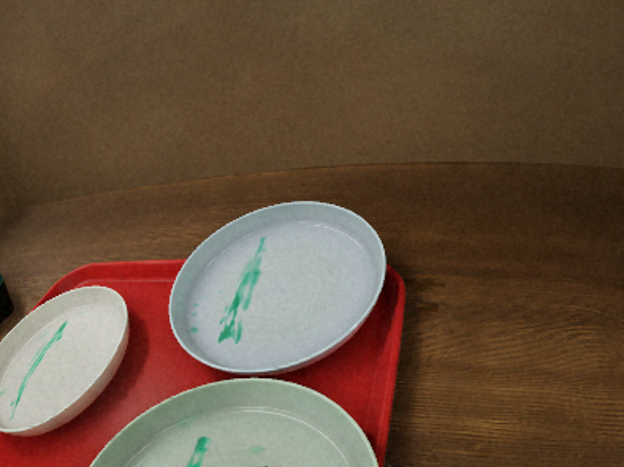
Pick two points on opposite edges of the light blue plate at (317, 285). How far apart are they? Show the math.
True size ~ 18.4 cm
Edge pixels: (171, 325), (384, 253)
Size in the image = sqrt((384 - 171)**2 + (325 - 253)**2) = 225 px
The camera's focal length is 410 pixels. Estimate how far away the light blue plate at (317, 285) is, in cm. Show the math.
Depth = focal length * true size / size in the image = 410 * 18.4 / 225 = 33.5 cm
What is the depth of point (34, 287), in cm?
47.6
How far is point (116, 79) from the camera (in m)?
0.542
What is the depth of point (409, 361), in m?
0.274
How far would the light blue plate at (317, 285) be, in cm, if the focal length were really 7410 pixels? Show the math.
Depth = focal length * true size / size in the image = 7410 * 18.4 / 225 = 606.0 cm
